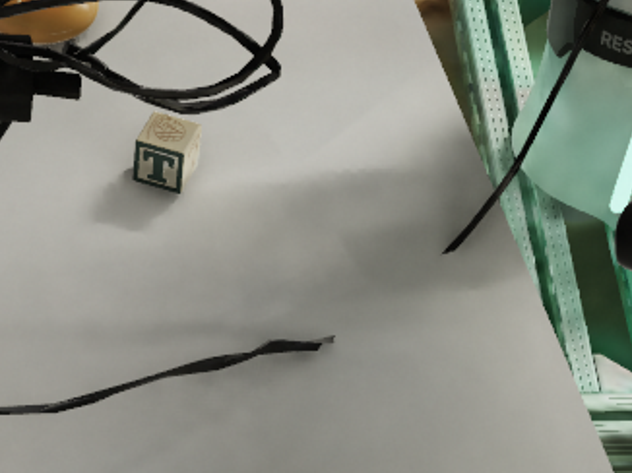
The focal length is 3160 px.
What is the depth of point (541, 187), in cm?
196.1
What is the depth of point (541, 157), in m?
1.96
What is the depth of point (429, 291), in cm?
177.2
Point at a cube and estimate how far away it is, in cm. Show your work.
Pixel: (165, 156)
Edge pixels: (156, 187), (176, 118)
Apparent span = √((176 − 156)² + (187 − 118)²) = 72 px
Physical span ≈ 4.1 cm
Depth = focal length × physical span ÷ apparent span = 3160 × 4.1 ÷ 72 = 179.9 cm
